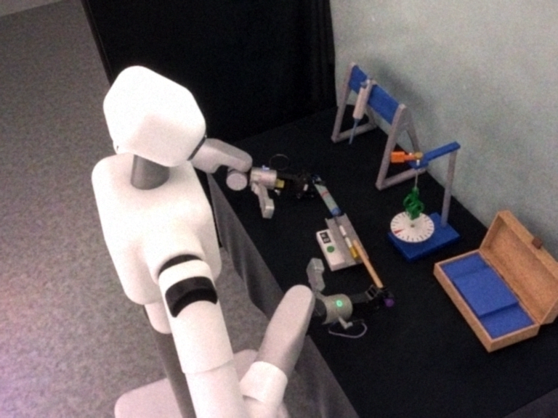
distance camera to the case at 516,265 - 4.7 ft
distance camera to the stand at 444,230 - 5.3 ft
distance camera to the clear tube at 329,202 - 5.5 ft
distance camera to point 471,388 - 4.2 ft
distance camera to the rod at 379,285 - 4.6 ft
